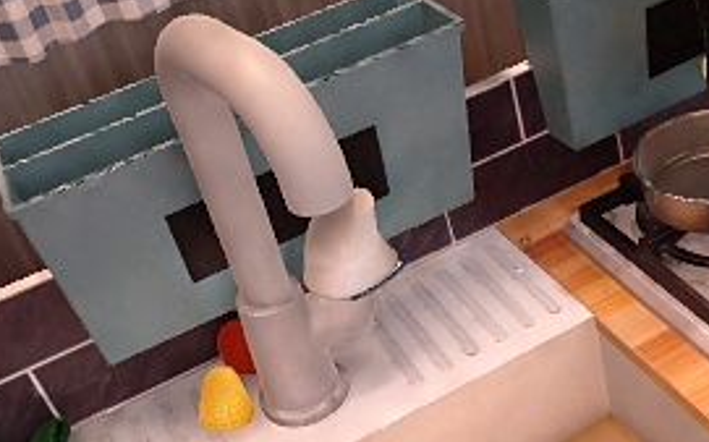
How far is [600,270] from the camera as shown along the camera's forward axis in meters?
0.629

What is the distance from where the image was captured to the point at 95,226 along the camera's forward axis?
537mm

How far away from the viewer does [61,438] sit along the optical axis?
60.6cm

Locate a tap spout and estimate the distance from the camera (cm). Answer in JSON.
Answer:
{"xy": [289, 132], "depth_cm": 39.9}

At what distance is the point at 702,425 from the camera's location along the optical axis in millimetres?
529

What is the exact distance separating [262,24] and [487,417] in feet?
0.991

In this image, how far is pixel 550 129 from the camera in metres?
0.667

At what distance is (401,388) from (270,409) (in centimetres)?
7.2

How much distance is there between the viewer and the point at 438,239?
2.224 feet

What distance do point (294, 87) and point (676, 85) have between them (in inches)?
13.27

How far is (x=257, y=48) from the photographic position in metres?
0.415

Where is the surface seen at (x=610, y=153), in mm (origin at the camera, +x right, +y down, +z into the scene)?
(170, -45, 703)

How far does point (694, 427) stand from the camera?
54.1cm

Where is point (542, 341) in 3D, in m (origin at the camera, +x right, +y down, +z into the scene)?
(0.105, 0.066, 0.593)
